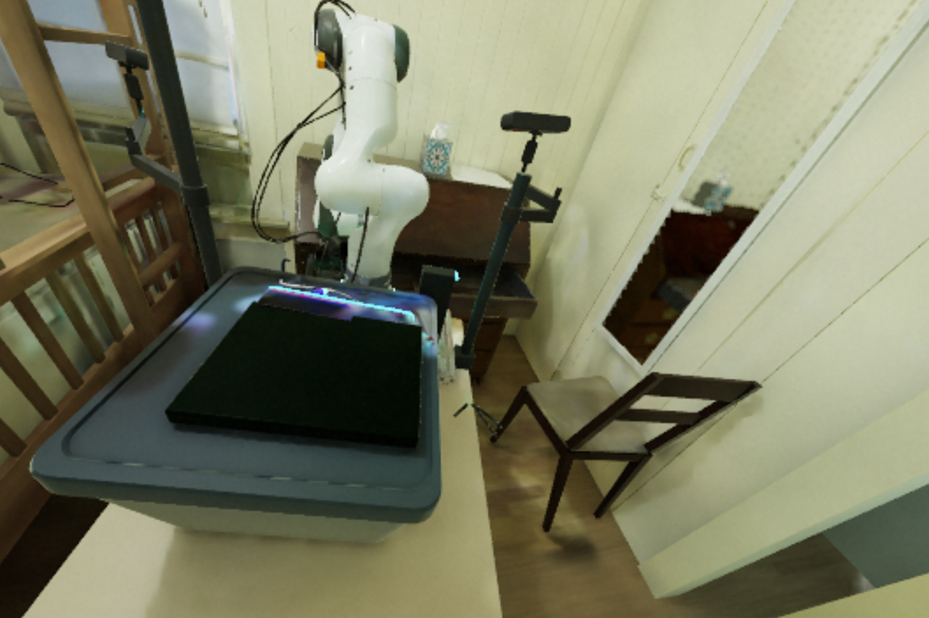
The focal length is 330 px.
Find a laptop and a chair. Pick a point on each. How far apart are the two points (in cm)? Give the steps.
Laptop: pixel (290, 381), depth ≈ 40.6 cm
Chair: pixel (573, 423), depth ≈ 125.8 cm
Offset in the image plane ≈ 77.3 cm
Depth offset = 125.8 − 40.6 = 85.2 cm
Distance = √(offset in the image plane² + depth offset²) = √(77.3² + 85.2²) = 115.0 cm
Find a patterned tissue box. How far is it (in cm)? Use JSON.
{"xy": [429, 162], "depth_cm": 141.9}
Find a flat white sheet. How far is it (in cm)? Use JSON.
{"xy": [485, 176], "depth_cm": 159.2}
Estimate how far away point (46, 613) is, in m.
0.396
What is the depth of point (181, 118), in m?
0.492
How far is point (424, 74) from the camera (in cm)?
140.3
